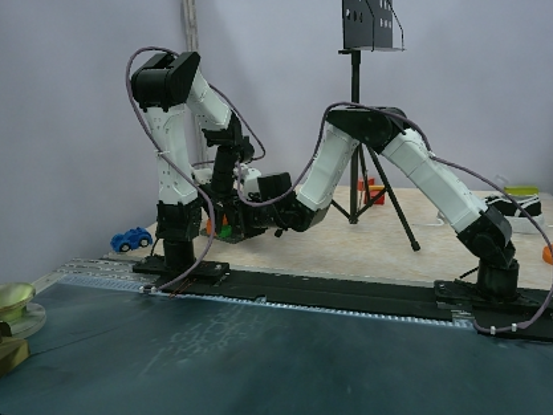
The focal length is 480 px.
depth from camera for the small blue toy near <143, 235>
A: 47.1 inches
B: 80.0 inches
A: 47.1 inches
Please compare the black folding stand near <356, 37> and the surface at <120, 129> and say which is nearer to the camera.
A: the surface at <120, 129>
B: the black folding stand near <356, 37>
B: the black folding stand near <356, 37>
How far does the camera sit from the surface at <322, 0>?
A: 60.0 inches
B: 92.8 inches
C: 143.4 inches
A: 60.0 inches
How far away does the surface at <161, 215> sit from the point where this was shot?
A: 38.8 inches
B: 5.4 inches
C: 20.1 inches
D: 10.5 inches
A: 38.8 inches
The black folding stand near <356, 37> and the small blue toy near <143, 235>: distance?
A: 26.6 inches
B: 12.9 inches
A: 26.6 inches
